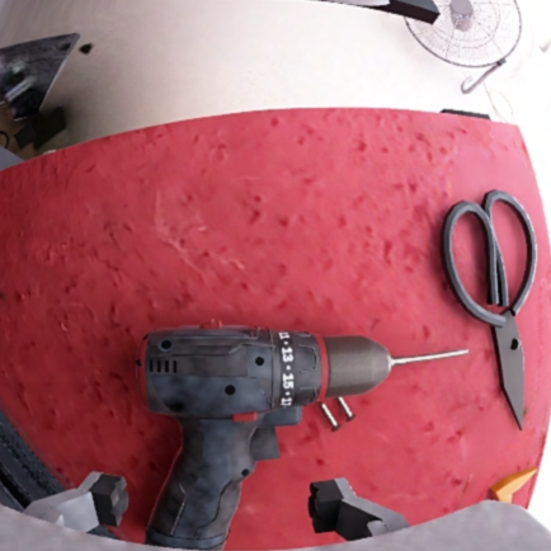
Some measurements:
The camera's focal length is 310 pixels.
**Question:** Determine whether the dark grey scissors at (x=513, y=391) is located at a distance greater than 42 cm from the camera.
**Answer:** no

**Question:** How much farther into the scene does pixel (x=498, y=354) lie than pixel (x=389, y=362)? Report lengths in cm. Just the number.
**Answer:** 4.6

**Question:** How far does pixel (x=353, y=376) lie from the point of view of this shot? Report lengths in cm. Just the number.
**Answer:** 15.7

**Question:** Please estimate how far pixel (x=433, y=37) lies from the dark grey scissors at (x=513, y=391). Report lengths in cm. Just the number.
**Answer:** 151.4

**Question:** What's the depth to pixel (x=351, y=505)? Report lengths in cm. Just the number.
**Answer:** 9.1

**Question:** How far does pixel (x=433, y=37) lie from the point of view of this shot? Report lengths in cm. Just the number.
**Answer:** 101.8

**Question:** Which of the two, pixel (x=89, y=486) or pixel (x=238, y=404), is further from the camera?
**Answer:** pixel (x=238, y=404)

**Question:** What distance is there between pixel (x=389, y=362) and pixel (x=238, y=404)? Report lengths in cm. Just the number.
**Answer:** 8.8

